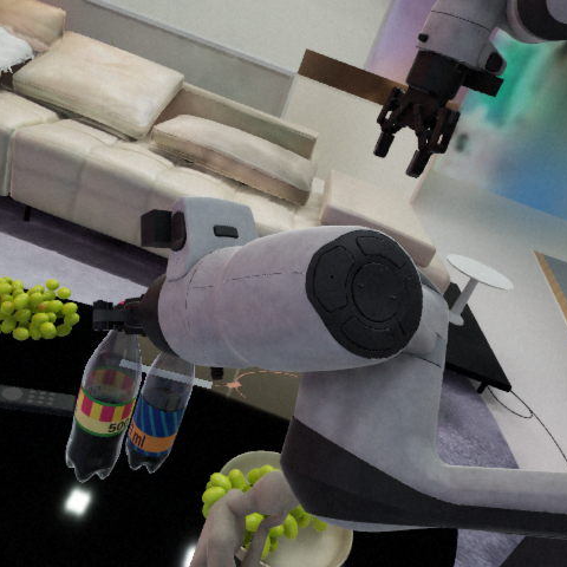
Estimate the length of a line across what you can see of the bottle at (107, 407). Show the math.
Real span ≈ 6.2 cm
Edges: (77, 399), (132, 414)
Span in the image = √((132 - 77)² + (414 - 399)²) = 57 px
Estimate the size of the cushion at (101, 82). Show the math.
Real span ≈ 62.4 cm
Edges: (34, 56), (164, 107)
Span in the image = √((164 - 34)² + (107 - 56)²) = 140 px
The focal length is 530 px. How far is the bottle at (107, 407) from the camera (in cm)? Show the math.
Depth = focal length × real span / span in the image = 530 × 6.2 / 57 = 57.6 cm
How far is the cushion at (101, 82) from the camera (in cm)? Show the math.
Depth = focal length × real span / span in the image = 530 × 62.4 / 140 = 236.2 cm
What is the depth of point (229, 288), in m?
0.312
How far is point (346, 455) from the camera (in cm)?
31.7
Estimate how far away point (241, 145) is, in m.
2.284
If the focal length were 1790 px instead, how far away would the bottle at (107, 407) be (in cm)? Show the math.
Depth = focal length × real span / span in the image = 1790 × 6.2 / 57 = 194.7 cm
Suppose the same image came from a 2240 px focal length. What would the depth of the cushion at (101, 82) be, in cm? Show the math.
Depth = focal length × real span / span in the image = 2240 × 62.4 / 140 = 998.4 cm
